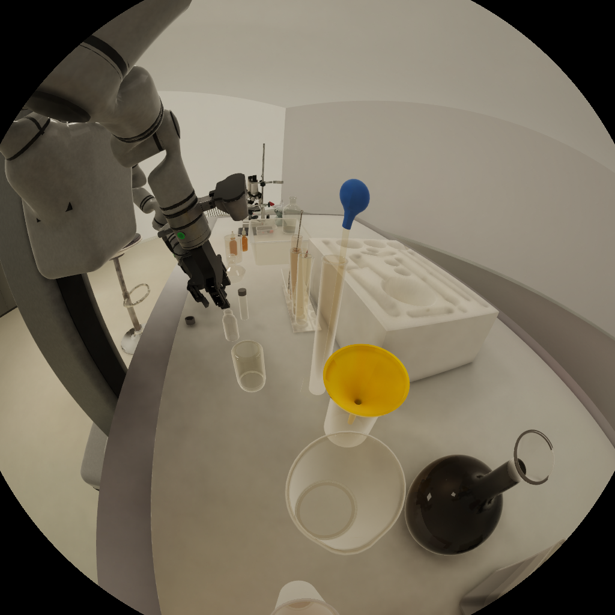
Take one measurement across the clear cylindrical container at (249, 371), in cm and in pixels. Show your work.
Physical span ≈ 5.0 cm
Edges: (234, 368), (264, 364)
Span in the image = √((264 - 234)² + (368 - 364)²) = 30 px
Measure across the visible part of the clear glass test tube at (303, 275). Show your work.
Physical span ≈ 12.3 cm
Edges: (301, 308), (305, 252)
Span in the image = √((305 - 301)² + (308 - 252)²) = 56 px
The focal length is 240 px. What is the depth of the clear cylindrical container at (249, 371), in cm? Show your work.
Distance = focal length · physical span / span in the image = 240 · 5.0 / 30 = 40.0 cm
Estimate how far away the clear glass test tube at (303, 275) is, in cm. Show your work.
Distance = focal length · physical span / span in the image = 240 · 12.3 / 56 = 52.7 cm
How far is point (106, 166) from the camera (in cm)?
25.5
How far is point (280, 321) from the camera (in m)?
0.595
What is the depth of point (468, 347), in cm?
44.5
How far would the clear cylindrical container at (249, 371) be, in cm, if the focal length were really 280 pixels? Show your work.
Distance = focal length · physical span / span in the image = 280 · 5.0 / 30 = 46.7 cm
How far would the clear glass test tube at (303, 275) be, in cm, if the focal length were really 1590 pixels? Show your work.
Distance = focal length · physical span / span in the image = 1590 · 12.3 / 56 = 349.2 cm
